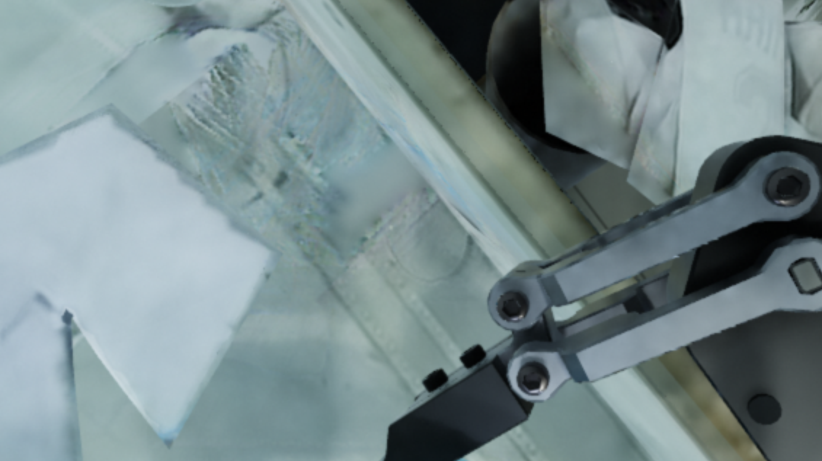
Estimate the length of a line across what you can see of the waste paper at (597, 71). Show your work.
Actual size ≈ 10.5 cm
Edges: (541, 56), (652, 87)
Size in pixels = √((652 − 541)² + (87 − 56)²) = 115 px
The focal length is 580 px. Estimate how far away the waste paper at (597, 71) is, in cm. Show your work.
Depth = focal length × actual size ÷ size in pixels = 580 × 10.5 ÷ 115 = 53.0 cm
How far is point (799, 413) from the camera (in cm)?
9.1
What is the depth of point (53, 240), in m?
0.18
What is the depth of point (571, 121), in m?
0.52
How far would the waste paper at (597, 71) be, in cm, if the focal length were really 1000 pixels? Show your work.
Depth = focal length × actual size ÷ size in pixels = 1000 × 10.5 ÷ 115 = 91.3 cm
